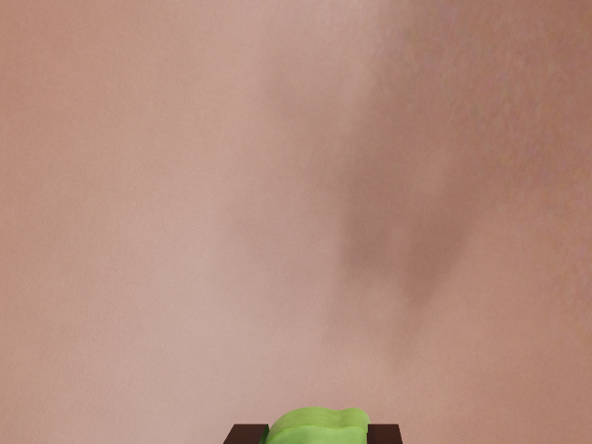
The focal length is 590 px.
[request] depth from camera for pixel (422, 205)
Use cm. Just the number.
[reply] 19.3
[request] How much distance separates the camera from the green letter at (346, 438), in cm? Just the number.
[reply] 11.2
[request] Give me the depth of pixel (388, 163). Use cm. Just the number.
[reply] 19.4
[request] In three-dimensional space, how far apart are pixel (388, 163) and the green letter at (346, 438), in cm? Just the number.
[reply] 10.4
[request] Pixel (75, 366) from pixel (204, 116), distance, in cm? Just the number.
[reply] 9.3
[request] what is distance of pixel (75, 366) to the camera
Use cm. Just the number.
[reply] 20.3
[request] Using depth, how far is pixel (422, 205) from pixel (369, 309), in cm? Just the number.
[reply] 3.9
[request] Please report the distance between the lens and pixel (369, 309). Use cm. Just the number.
[reply] 19.5
